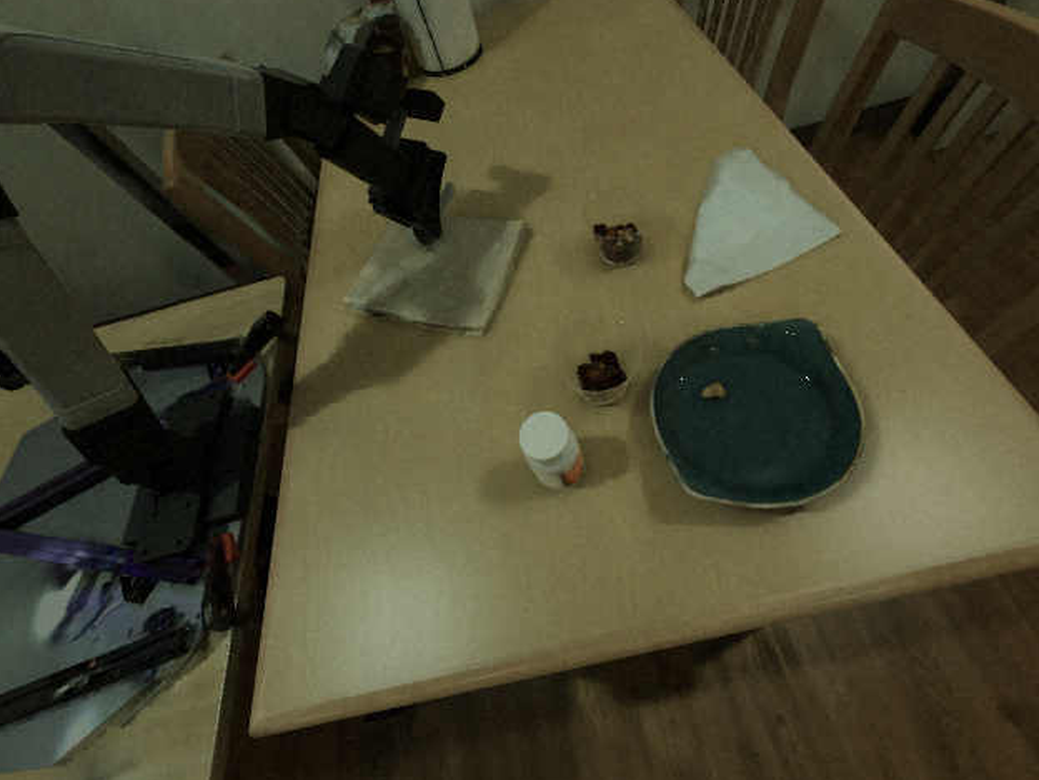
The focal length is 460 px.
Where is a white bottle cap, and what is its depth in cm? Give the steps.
Position in the image: (545, 435)
Edges: (545, 412), (545, 465)
Size in the image = 465 − 412 = 53 px
Real size ≈ 4.6 cm
Depth = focal length × real size ÷ size in the image = 460 × 4.6 ÷ 53 = 39.9 cm
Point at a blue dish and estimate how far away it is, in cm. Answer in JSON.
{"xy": [775, 369], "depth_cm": 47.2}
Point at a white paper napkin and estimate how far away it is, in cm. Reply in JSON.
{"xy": [740, 247], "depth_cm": 56.7}
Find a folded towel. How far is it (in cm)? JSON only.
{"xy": [410, 290], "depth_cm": 63.6}
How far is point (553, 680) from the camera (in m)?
1.006
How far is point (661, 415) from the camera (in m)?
0.461
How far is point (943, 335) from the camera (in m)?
0.469
